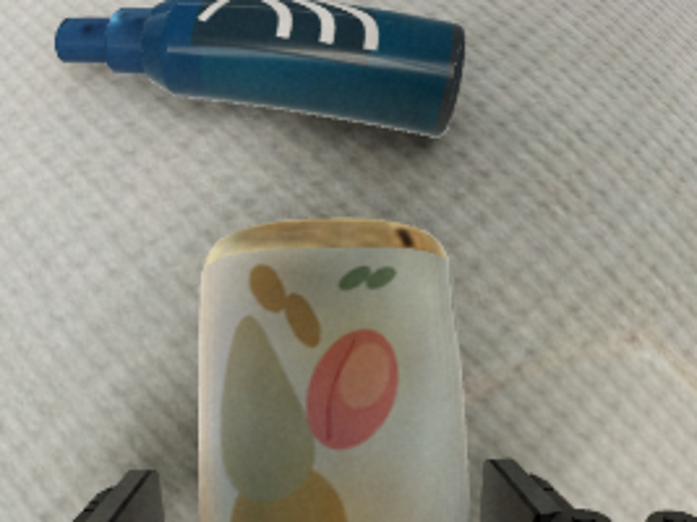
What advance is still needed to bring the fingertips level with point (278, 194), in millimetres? 54 mm
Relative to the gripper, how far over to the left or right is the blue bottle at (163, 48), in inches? 2.1 in left
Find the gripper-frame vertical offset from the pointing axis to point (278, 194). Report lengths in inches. 3.3 in up
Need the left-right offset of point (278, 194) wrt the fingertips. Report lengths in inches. 0.6 in left
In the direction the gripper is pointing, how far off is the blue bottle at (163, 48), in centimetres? 3.6 cm
